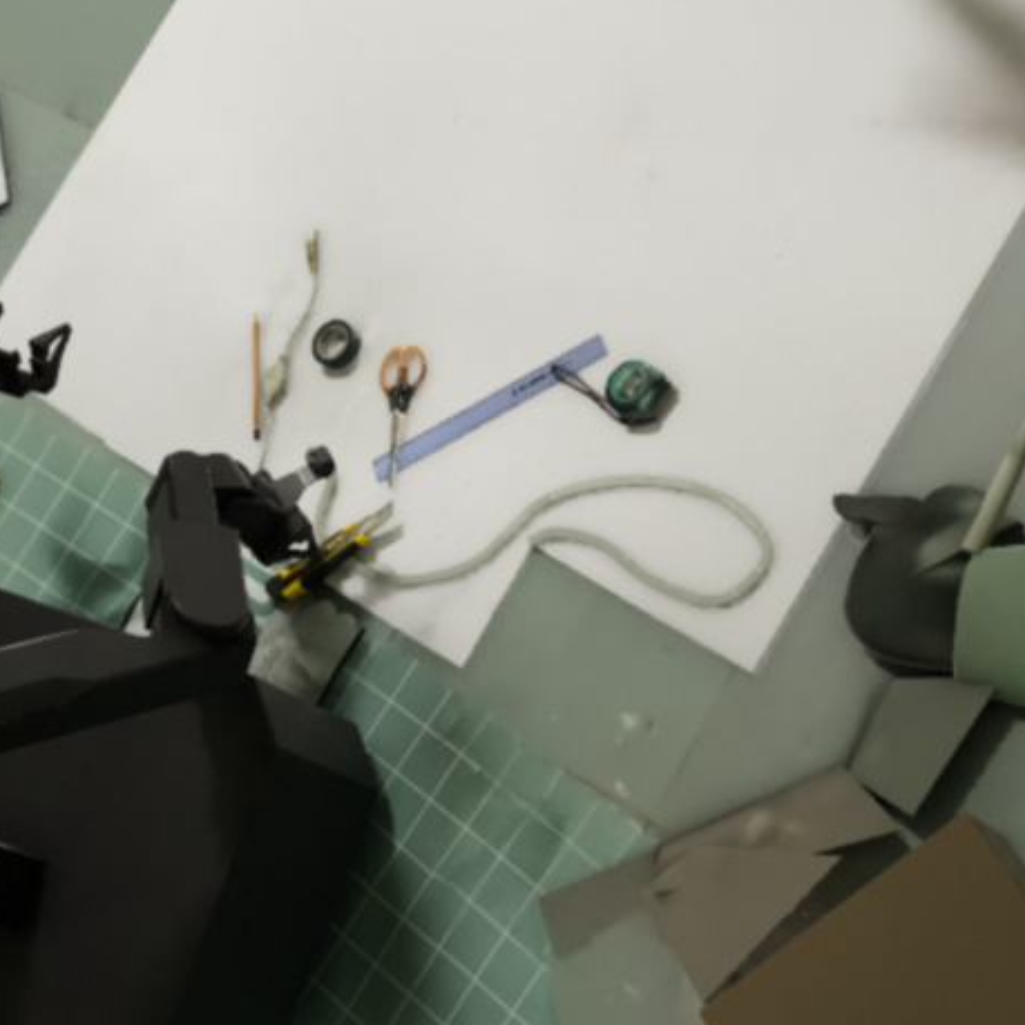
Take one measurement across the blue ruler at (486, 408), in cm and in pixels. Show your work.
Real size ≈ 28.1 cm
Edges: (397, 459), (603, 344)
Apparent size = √((603 − 397)² + (459 − 344)²) = 236 px
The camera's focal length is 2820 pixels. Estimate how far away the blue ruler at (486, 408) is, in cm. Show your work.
Depth = focal length × real size / apparent size = 2820 × 28.1 / 236 = 335.8 cm
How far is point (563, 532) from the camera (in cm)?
311.1
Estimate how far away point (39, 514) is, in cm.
352.6
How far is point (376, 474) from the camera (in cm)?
327.1
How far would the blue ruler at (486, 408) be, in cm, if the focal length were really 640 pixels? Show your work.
Depth = focal length × real size / apparent size = 640 × 28.1 / 236 = 76.2 cm
